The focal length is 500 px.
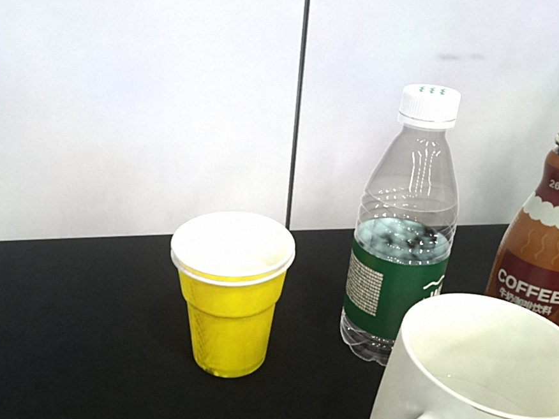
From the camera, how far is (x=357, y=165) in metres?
0.490

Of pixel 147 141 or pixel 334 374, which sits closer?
pixel 334 374

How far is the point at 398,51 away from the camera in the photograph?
0.446m

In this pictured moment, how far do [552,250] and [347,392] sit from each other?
158mm

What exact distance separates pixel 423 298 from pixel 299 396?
0.097m

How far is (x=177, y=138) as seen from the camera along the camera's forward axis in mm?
441

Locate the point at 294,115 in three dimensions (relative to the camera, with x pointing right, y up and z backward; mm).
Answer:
(13, 84, -454)

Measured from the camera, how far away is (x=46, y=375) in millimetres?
312

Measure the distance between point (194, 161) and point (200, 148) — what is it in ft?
0.044

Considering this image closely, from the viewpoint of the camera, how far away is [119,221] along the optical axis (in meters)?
0.466

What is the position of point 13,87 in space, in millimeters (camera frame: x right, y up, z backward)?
(-213, 98, -394)

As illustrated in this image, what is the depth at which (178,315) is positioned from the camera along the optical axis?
14.73 inches

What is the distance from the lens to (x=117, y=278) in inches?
16.16

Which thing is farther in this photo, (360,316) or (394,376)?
(360,316)

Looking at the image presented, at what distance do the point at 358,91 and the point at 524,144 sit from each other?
188 millimetres

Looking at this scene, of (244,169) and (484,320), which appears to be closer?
(484,320)

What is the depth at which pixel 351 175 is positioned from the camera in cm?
49.4

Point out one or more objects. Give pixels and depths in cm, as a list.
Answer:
- yellow cup (248, 307): 29.0 cm
- orange brown coffee bottle (547, 284): 33.4 cm
- clear water bottle (403, 254): 29.8 cm
